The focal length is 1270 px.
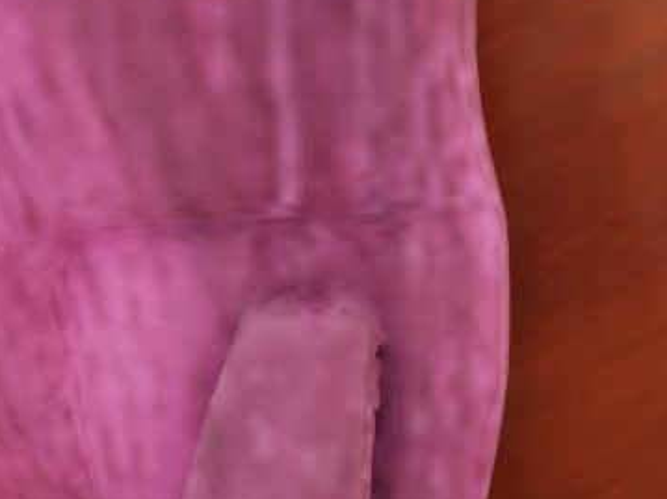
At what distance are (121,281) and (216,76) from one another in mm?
16

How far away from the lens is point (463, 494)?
3.20 inches

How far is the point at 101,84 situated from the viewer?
0.075 meters

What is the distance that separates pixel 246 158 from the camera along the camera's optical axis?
0.240 feet

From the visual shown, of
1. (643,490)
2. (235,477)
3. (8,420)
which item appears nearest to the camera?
(235,477)

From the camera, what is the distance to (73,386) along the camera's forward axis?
8.7 cm

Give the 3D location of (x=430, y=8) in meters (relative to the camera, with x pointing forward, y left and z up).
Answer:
(0.074, -0.006, 0.014)

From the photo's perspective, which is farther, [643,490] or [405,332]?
[643,490]

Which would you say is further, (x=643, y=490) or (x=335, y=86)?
(x=643, y=490)

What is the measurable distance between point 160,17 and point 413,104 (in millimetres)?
15

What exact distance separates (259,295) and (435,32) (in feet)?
0.061

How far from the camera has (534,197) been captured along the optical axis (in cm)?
12.7

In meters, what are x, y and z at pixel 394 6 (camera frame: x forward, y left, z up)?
(0.072, -0.003, 0.014)

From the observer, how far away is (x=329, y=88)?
72 mm

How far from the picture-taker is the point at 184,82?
0.073 m

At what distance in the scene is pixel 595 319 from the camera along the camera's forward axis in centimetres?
12.2

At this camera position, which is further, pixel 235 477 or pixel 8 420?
pixel 8 420

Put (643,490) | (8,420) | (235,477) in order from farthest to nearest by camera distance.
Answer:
(643,490) → (8,420) → (235,477)

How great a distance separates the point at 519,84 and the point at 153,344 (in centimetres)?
6.3

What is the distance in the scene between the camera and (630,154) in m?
0.124

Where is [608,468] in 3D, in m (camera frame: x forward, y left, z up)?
(0.119, -0.026, -0.021)

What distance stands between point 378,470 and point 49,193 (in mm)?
26
